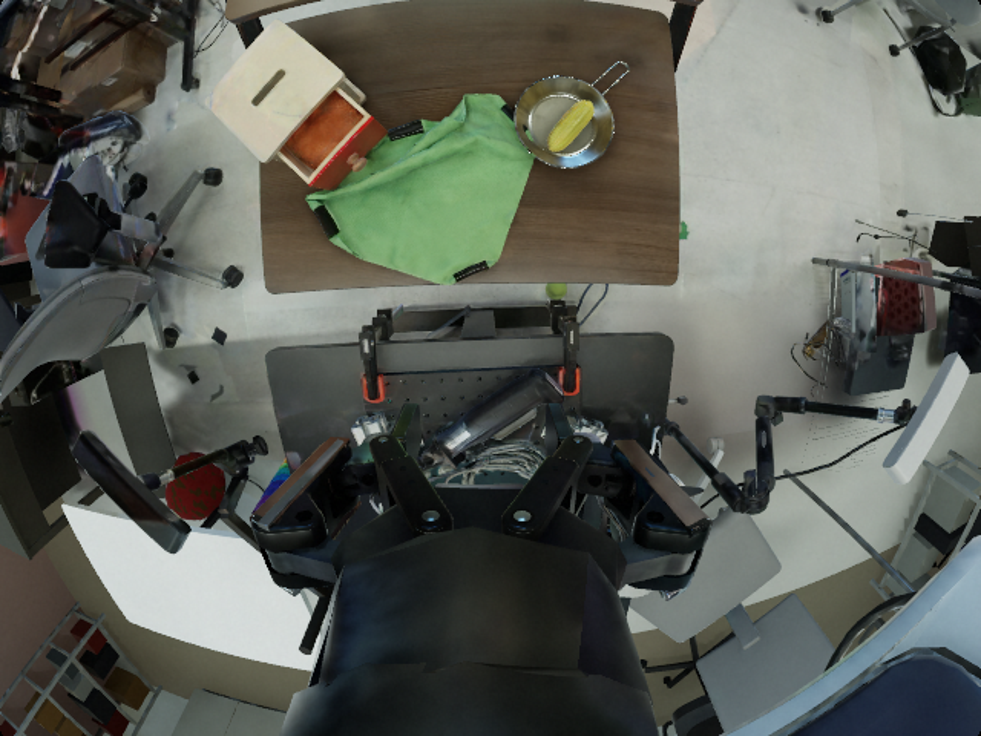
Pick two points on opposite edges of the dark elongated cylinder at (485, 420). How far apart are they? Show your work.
Actual size ~ 5.5 cm
Edges: (476, 404), (498, 440)
Apparent size = sqrt((498 - 476)**2 + (440 - 404)**2) = 42 px
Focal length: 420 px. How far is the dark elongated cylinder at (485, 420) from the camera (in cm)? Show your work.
Distance = focal length * actual size / apparent size = 420 * 5.5 / 42 = 55.0 cm
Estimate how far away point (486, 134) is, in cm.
50.3
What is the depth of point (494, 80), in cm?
49.3
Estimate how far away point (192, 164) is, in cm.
111.0
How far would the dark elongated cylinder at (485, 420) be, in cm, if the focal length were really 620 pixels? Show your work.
Distance = focal length * actual size / apparent size = 620 * 5.5 / 42 = 81.2 cm
